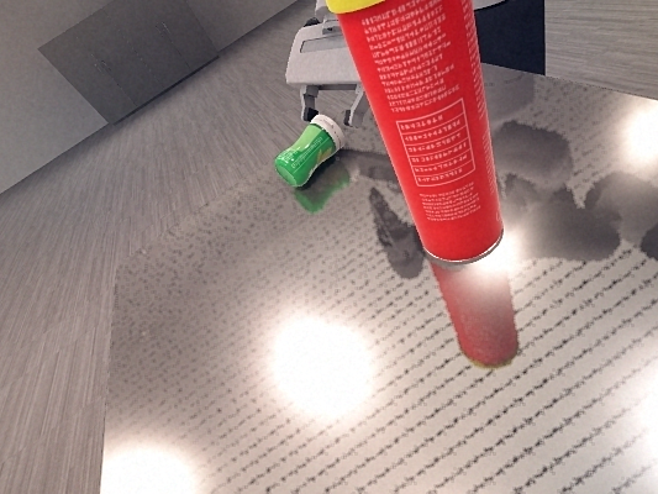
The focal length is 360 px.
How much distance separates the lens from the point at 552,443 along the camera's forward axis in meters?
0.19

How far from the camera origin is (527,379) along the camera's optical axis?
0.22 metres

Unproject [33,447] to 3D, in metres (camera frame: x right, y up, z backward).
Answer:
(-1.264, -0.860, -1.560)

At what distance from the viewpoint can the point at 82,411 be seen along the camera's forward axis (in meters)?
1.58

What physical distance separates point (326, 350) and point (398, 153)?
165mm

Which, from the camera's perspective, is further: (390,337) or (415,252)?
(415,252)

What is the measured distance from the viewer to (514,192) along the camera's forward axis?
315 millimetres

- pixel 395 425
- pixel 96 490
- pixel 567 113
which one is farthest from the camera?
pixel 96 490

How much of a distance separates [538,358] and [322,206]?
0.27m

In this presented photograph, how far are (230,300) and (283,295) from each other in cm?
6.7

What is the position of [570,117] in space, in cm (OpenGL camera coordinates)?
(23.6, 12.6, -34.4)

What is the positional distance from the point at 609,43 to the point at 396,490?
223.7cm

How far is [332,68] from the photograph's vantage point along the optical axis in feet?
1.44

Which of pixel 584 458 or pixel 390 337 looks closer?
pixel 584 458

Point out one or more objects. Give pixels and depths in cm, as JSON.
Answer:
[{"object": "red chip can", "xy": [427, 63], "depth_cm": 17.7}, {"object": "green gum jar", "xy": [298, 158], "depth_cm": 43.8}]

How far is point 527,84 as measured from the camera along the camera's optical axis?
0.41 metres

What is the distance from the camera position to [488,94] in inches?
16.78

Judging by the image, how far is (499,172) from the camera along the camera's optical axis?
0.34 m
